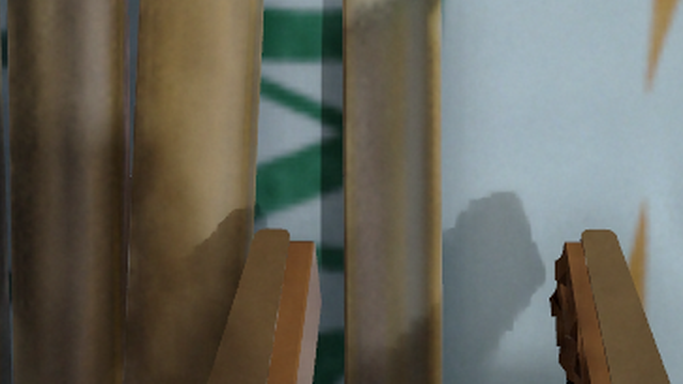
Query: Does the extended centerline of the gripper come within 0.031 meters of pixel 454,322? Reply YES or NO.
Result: YES
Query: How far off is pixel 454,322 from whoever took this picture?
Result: 0.12 meters
